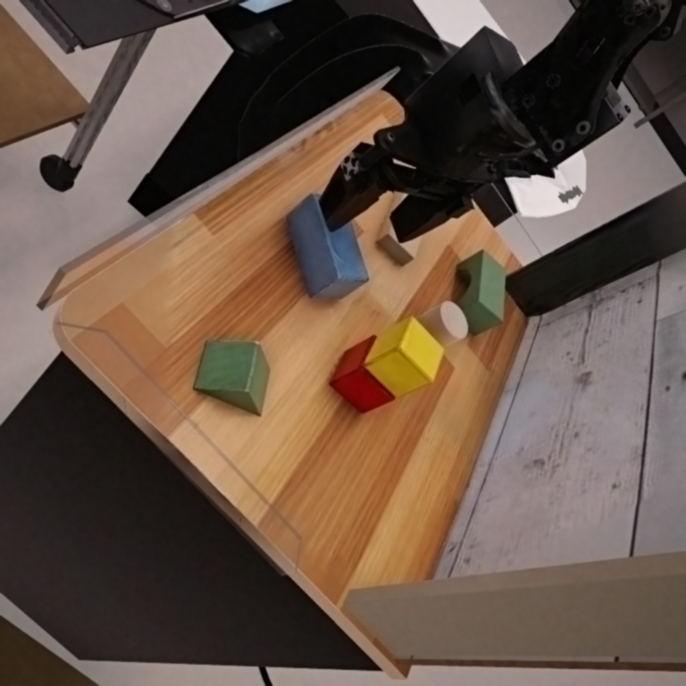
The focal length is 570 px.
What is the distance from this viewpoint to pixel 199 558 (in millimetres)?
331

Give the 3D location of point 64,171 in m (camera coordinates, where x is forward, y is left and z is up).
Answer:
(0.821, 0.401, 0.248)

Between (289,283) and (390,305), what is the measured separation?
0.088m

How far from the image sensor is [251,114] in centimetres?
74.0

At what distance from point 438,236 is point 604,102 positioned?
24.6cm

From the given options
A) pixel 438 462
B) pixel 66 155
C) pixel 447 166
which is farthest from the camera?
pixel 66 155

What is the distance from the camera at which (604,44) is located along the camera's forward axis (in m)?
0.226

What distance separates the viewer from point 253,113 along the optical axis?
29.01 inches

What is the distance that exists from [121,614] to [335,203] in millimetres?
383

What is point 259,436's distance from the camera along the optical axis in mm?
295

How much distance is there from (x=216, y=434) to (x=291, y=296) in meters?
0.105

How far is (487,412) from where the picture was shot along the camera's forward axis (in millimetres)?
434

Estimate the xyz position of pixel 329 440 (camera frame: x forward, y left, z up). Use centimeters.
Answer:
(32.3, 0.8, -5.6)

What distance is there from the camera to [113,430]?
28.5cm

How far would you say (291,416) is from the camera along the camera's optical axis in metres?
0.313

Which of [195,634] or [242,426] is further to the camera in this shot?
[195,634]

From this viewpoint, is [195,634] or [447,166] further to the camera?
[195,634]
